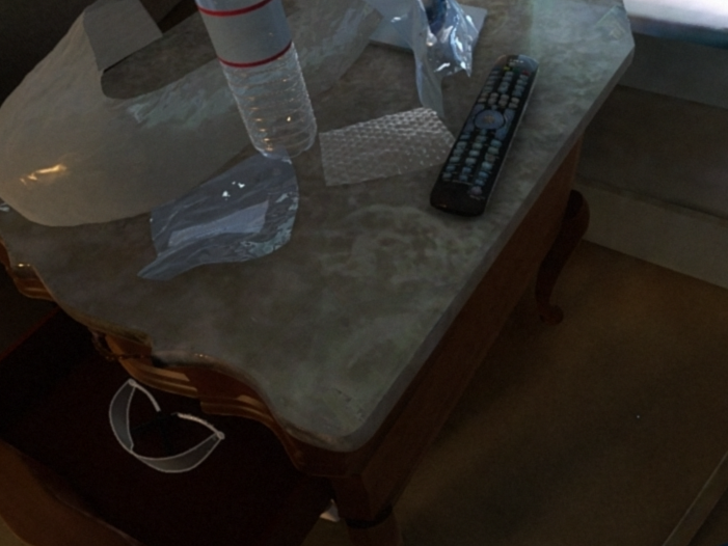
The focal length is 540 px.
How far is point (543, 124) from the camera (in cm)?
51.7
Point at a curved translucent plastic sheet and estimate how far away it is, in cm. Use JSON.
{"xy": [65, 155], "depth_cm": 42.6}
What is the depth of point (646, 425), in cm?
91.3
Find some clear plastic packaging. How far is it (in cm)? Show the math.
Position in the image: (341, 161)
Edges: (322, 161), (449, 131)
Size in pixels = √((449 - 322)² + (161 - 131)²) = 130 px
Actual size ≈ 12.1 cm
Depth = focal length · actual size / size in pixels = 540 · 12.1 / 130 = 50.3 cm
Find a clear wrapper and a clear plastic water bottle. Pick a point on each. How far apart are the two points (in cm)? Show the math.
Clear wrapper: pixel (245, 198), depth ≈ 47.6 cm
Clear plastic water bottle: pixel (260, 97), depth ≈ 45.6 cm
Offset in the image plane ≈ 8.3 cm
Depth offset = 47.6 - 45.6 = 2.0 cm
Distance = √(offset in the image plane² + depth offset²) = √(8.3² + 2.0²) = 8.5 cm
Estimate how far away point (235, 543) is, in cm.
53.8
